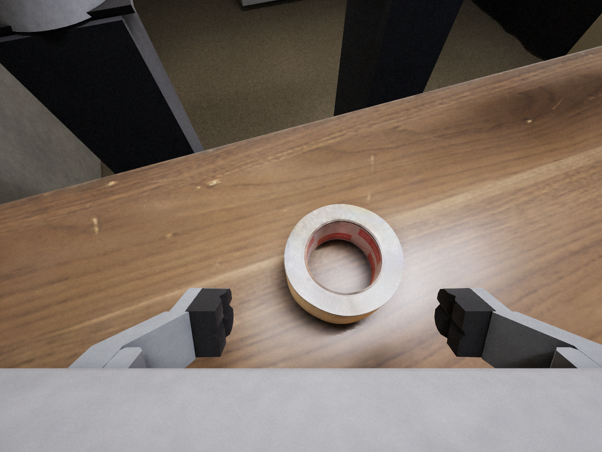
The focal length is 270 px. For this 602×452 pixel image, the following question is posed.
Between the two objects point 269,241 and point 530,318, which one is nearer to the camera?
point 530,318

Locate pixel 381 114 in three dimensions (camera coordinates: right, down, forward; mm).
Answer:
(72, -99, 236)

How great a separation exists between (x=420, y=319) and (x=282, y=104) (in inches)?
60.69

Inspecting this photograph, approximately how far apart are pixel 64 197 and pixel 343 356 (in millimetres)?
226

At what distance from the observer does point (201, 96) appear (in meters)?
1.536

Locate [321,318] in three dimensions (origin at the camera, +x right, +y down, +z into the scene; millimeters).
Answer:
(12, 54, 156)

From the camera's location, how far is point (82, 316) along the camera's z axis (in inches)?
6.46

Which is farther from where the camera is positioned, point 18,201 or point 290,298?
point 18,201

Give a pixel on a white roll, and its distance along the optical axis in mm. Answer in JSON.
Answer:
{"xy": [388, 257], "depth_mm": 147}

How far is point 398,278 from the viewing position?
0.463 ft

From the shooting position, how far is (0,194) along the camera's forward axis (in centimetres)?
75.5

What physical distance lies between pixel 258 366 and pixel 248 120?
1473 mm

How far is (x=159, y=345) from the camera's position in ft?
0.253

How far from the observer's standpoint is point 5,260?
0.593 feet

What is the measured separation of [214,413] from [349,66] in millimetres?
661

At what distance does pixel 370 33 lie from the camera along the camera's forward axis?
1.534 ft

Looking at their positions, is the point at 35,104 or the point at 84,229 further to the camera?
the point at 35,104

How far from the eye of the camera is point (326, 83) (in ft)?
5.161
